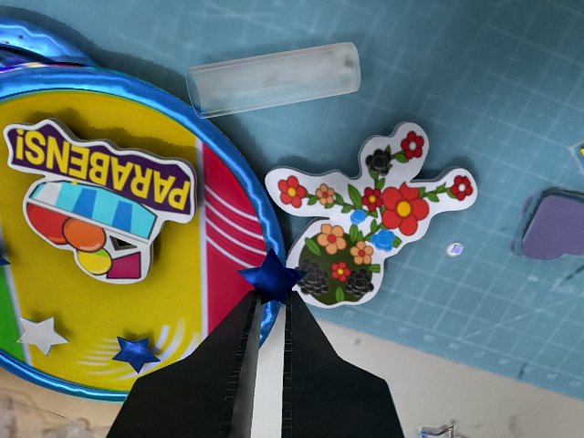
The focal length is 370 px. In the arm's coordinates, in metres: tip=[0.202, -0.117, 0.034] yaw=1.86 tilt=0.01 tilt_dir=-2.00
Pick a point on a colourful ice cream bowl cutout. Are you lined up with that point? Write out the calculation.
Colourful ice cream bowl cutout: at (88, 177)
Spot straight below the gripper: (279, 244)
Offset right in the picture ≈ -0.050 m
Offset up in the picture ≈ 0.022 m
Picture right, in the arm's axes = (cos(yaw), sin(yaw)) = (cos(1.86), sin(1.86)) = (-0.285, 0.958)
Picture up, in the arm's axes = (-sin(yaw), cos(yaw)) = (-0.958, -0.285)
Move = offset right × picture right + offset up × picture up = -0.050 × (-0.285, 0.958) + 0.022 × (-0.958, -0.285) = (-0.007, -0.054) m
Target = tip + move = (0.202, -0.117) + (-0.007, -0.054) = (0.195, -0.171) m
Distance to move = √((-0.007)² + (-0.054)²) = 0.054 m
Lined up (within 0.02 m)? 0.054 ≥ 0.02, so no
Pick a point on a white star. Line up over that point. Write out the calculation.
White star: at (38, 331)
Spot straight below the gripper: (279, 244)
Offset right in the picture ≈ -0.078 m
Offset up in the picture ≈ -0.030 m
Picture right, in the arm's axes = (cos(yaw), sin(yaw)) = (cos(1.86), sin(1.86)) = (-0.285, 0.958)
Picture up, in the arm's axes = (-sin(yaw), cos(yaw)) = (-0.958, -0.285)
Move = offset right × picture right + offset up × picture up = -0.078 × (-0.285, 0.958) + (-0.030) × (-0.958, -0.285) = (0.051, -0.066) m
Target = tip + move = (0.202, -0.117) + (0.051, -0.066) = (0.253, -0.183) m
Distance to move = √(0.051² + (-0.066)²) = 0.083 m
Lined up already (within 0.02 m)? 0.083 ≥ 0.02, so no
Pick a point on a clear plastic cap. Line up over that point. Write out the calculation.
Clear plastic cap: at (306, 65)
Spot straight below the gripper: (279, 244)
Offset right in the picture ≈ 0.007 m
Offset up in the picture ≈ 0.049 m
Picture right, in the arm's axes = (cos(yaw), sin(yaw)) = (cos(1.86), sin(1.86)) = (-0.285, 0.958)
Picture up, in the arm's axes = (-sin(yaw), cos(yaw)) = (-0.958, -0.285)
Move = offset right × picture right + offset up × picture up = 0.007 × (-0.285, 0.958) + 0.049 × (-0.958, -0.285) = (-0.049, -0.007) m
Target = tip + move = (0.202, -0.117) + (-0.049, -0.007) = (0.153, -0.124) m
Distance to move = √((-0.049)² + (-0.007)²) = 0.049 m
Lined up already (within 0.02 m)? 0.049 ≥ 0.02, so no
